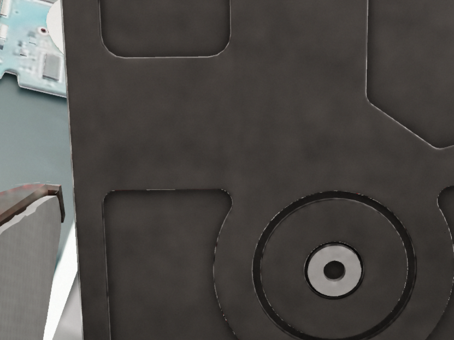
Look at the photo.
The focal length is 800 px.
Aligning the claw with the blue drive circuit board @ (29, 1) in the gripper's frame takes 11 centimeters to the left and 5 centimeters down.
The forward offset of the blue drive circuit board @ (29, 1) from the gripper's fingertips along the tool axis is 24 centimeters.
